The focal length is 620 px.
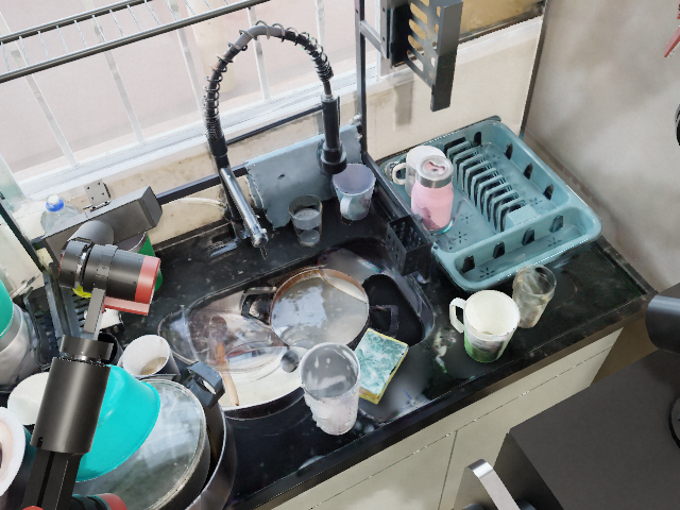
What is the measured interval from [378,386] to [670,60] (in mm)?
728

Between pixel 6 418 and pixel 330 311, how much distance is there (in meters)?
0.600

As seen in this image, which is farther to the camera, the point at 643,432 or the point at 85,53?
the point at 85,53

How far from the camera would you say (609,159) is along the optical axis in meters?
1.244

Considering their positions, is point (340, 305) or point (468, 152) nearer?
point (340, 305)

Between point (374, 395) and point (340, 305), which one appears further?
point (340, 305)

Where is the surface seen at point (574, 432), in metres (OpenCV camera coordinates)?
(0.195, 0.148, 0.512)

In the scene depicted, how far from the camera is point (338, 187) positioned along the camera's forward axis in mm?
1288

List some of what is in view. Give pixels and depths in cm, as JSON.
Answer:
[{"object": "white cup", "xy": [323, 383], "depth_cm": 101.6}, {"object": "teal drying rack", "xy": [462, 228], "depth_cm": 127.7}, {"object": "clear drinking glass", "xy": [537, 278], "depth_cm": 109.7}, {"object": "clear round glassware", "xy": [222, 341], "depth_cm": 118.5}]

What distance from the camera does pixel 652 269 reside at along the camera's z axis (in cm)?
123.9

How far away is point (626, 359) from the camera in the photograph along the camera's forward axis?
1.434m

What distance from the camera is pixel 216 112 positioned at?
3.237 ft

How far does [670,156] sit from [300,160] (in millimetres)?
672

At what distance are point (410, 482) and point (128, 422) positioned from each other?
2.329ft

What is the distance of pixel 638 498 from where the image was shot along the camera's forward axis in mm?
477

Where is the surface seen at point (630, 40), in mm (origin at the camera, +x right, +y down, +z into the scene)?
(511, -376, 1083)

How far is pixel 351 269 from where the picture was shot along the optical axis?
136.8 cm

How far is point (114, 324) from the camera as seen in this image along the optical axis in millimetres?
1032
